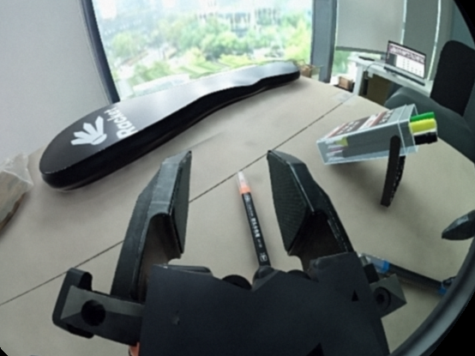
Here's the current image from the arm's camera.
Please report the left/right offset of the point at <63, 223> from the gripper. A rough figure will do.
left by 22 cm
Horizontal alignment with the brown package located at <0, 190> requires moving which way, left or right?
left
What about the point at <264, 121>, within 10 cm of the jaw tips?
no
Which way must you shift to be aligned with the black racket bag located at <121, 128>: left or right?
left
The point at <121, 227> is on the left or the right of the end effector?
left
Does the TCP fall short of the black racket bag located at <121, 128> after 10 cm along its heading?
yes
Along the gripper's pointing direction, would the brown package located at <0, 190> lie beyond a 1.5 cm advance?
yes
